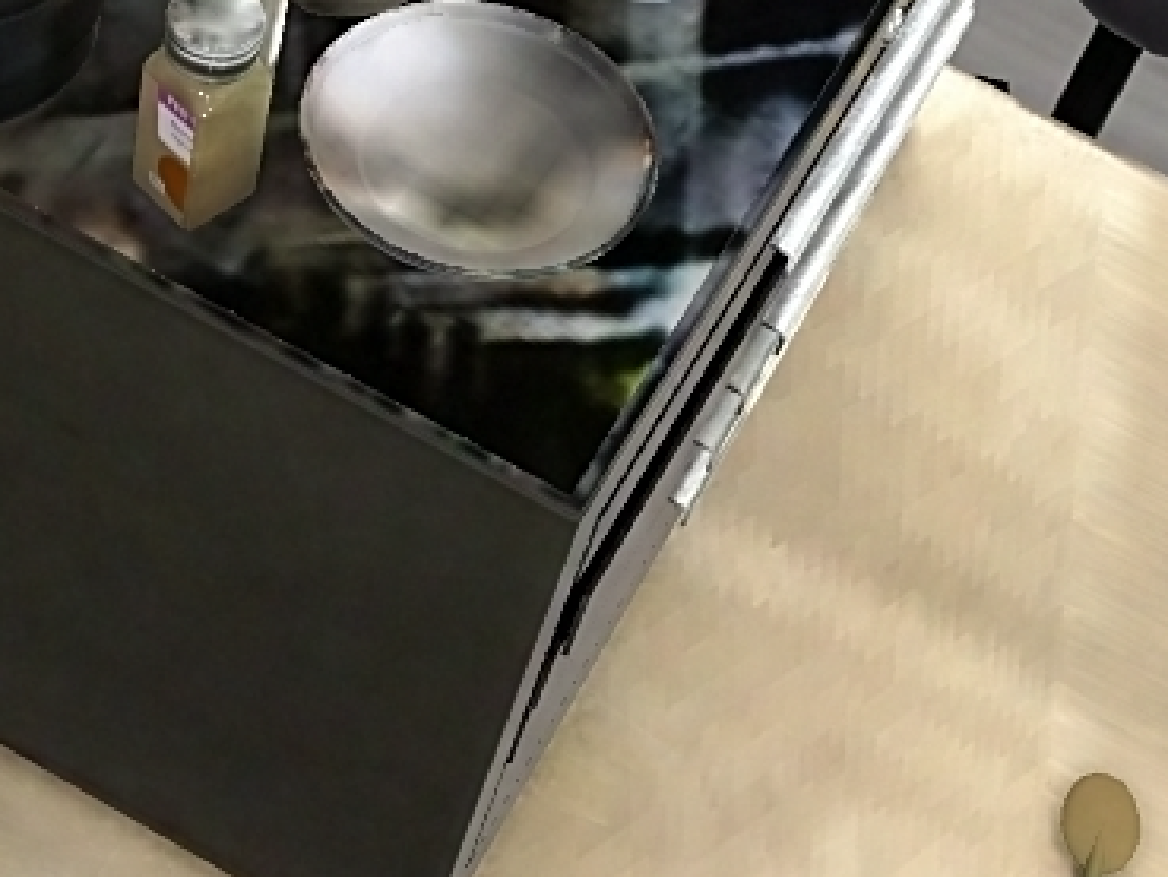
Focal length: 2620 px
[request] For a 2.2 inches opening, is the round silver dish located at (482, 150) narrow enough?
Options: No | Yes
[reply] No
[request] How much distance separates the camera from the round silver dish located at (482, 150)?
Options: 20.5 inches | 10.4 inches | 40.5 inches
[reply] 40.5 inches
